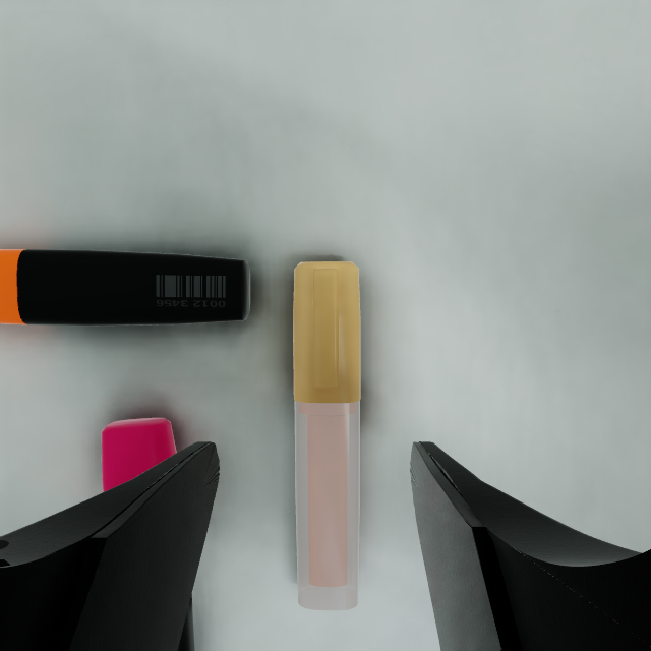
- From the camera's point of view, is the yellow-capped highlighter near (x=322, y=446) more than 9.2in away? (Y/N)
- N
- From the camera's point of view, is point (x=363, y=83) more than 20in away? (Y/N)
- N
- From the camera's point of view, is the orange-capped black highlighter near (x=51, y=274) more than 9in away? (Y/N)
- N
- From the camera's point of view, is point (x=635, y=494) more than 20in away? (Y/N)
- N
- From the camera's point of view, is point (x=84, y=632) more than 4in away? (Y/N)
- N
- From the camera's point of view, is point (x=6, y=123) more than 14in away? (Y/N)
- N
